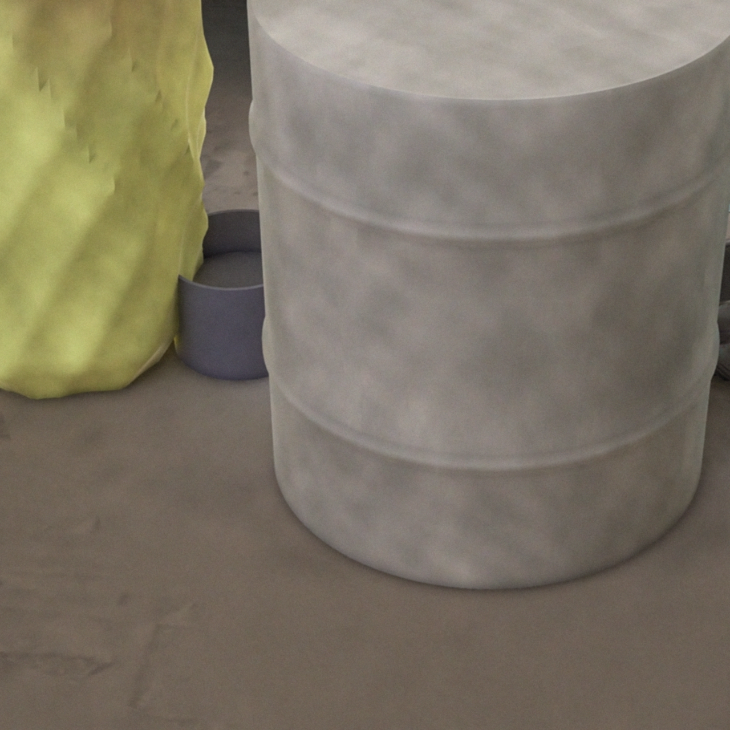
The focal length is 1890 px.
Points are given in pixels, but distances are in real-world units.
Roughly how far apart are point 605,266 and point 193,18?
455mm

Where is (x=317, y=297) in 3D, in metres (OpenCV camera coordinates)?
(-0.036, -0.052, 1.445)

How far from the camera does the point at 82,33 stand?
1.515m

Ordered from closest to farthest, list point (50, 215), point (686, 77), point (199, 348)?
point (686, 77) → point (50, 215) → point (199, 348)

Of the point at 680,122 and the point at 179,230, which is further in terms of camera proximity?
the point at 179,230

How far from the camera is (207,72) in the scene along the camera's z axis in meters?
1.674

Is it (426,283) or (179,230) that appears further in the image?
(179,230)

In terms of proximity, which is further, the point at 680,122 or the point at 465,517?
the point at 465,517

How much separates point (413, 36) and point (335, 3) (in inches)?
3.20

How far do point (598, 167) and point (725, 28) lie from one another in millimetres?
151

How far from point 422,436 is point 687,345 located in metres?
0.222

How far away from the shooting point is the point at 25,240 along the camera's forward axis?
5.323 ft

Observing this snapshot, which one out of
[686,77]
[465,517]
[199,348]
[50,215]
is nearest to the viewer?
[686,77]

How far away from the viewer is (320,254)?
4.651 feet

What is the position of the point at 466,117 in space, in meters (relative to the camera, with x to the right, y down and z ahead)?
(0.069, -0.169, 1.293)

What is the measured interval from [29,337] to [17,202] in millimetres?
148

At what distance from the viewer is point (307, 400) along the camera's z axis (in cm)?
151.8

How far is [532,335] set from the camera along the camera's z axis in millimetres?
1397

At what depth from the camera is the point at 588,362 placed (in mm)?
1423

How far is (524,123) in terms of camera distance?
129.3 centimetres

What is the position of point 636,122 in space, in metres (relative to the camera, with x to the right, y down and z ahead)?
(0.189, -0.169, 1.317)

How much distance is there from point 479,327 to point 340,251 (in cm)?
11.7

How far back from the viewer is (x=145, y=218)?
1.640 metres
